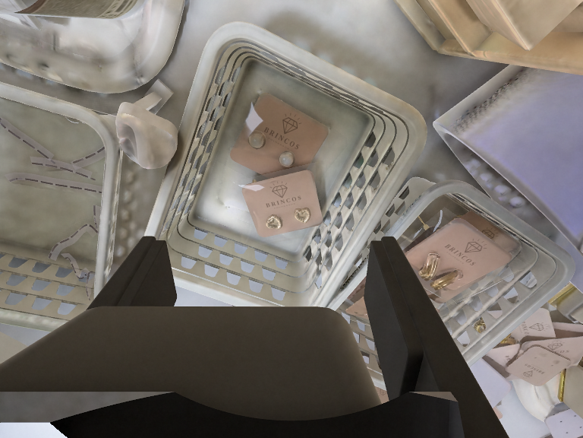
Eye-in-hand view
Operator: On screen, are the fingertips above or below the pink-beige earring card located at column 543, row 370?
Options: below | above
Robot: above
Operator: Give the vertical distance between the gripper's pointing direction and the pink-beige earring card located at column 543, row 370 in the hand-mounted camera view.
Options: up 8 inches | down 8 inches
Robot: down 8 inches
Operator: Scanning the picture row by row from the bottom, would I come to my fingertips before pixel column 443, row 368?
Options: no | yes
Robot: no
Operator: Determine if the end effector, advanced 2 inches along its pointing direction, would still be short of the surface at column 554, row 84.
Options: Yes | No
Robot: Yes
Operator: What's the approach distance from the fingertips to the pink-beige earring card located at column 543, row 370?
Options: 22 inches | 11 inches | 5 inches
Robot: 5 inches
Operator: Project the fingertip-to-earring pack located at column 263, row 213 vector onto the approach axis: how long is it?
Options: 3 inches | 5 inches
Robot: 5 inches
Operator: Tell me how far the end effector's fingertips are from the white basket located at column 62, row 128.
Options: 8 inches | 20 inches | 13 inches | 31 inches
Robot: 8 inches
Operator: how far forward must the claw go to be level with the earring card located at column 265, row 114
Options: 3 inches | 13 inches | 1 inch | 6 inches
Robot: 6 inches
